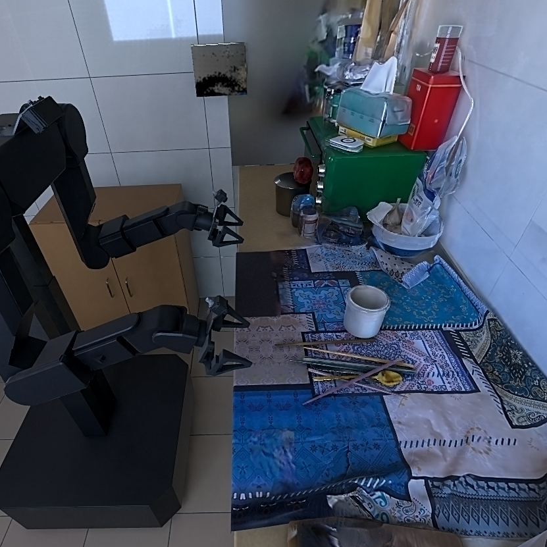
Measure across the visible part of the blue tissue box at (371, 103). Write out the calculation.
Actual size ≈ 20.2 cm
Endpoints: (337, 114), (400, 94)
Apparent size = √((400 - 337)² + (114 - 94)²) = 66 px
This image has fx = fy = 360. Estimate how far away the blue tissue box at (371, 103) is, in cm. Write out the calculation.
Depth = focal length × actual size / apparent size = 360 × 20.2 / 66 = 110.2 cm
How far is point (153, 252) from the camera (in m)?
1.580
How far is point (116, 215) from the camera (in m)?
1.515
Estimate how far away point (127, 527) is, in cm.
126.0
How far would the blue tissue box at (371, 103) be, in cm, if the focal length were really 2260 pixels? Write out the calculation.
Depth = focal length × actual size / apparent size = 2260 × 20.2 / 66 = 691.7 cm
